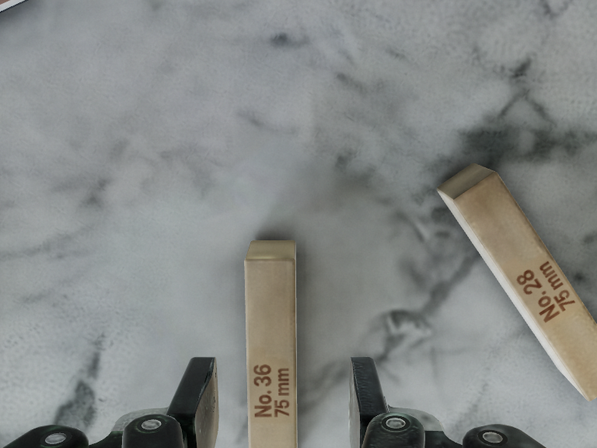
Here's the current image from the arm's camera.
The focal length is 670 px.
the camera and pixel x=176, y=432 more than 4.1 in apart? Yes or no? yes
How far off is pixel x=144, y=331 from whoever took this picture? Round it. Tell me briefly. Pixel x=144, y=331 sits about 9 in away.
I want to know how far pixel x=144, y=331 is from pixel x=221, y=208. Round it. Tell me briefly. 2 in
distance from camera to pixel x=399, y=242? Round it. Tell me briefly. Estimated at 9 in.
Work out how far pixel x=427, y=203 is from the camera's viewpoint. Round it. Tell me briefly. Approximately 8 in.
Distance of pixel x=206, y=169 from camera < 10 in? Yes or no? yes
